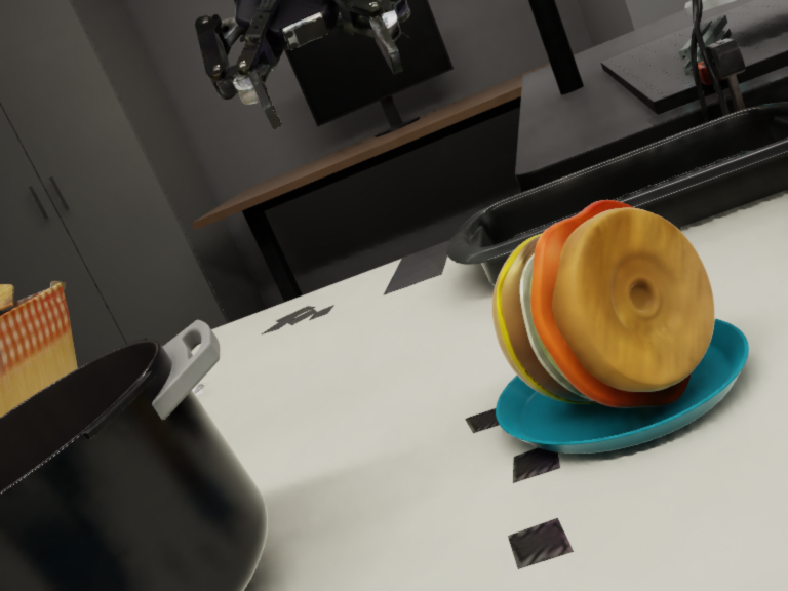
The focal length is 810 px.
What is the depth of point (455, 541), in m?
0.27
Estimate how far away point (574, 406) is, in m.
0.32
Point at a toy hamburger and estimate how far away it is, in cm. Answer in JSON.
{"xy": [626, 299], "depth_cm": 28.0}
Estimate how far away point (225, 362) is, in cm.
63.0
